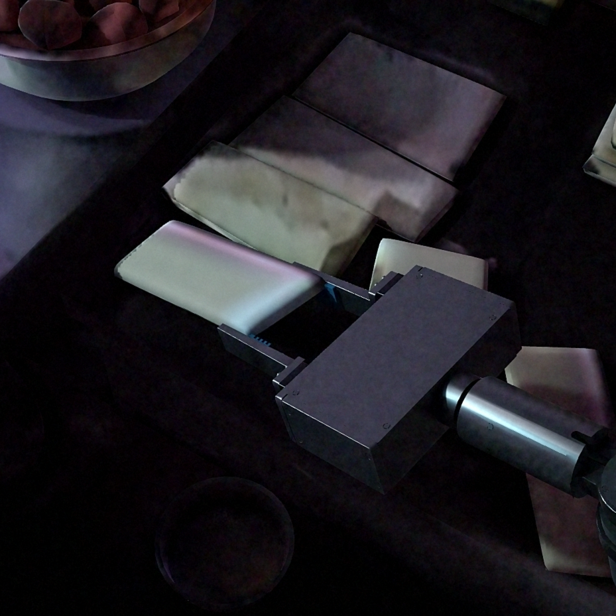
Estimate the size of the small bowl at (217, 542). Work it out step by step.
Physical span ≈ 10.8 cm
Edges: (177, 593), (271, 492)
Span in the image = √((271 − 177)² + (593 − 492)²) = 138 px
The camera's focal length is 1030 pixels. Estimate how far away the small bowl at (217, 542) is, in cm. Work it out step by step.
Depth = focal length × physical span / span in the image = 1030 × 10.8 / 138 = 80.6 cm
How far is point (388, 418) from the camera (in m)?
0.611
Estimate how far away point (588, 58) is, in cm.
99.1
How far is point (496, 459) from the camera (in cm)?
75.5
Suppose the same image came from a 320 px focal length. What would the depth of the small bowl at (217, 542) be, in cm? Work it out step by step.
Depth = focal length × physical span / span in the image = 320 × 10.8 / 138 = 25.0 cm
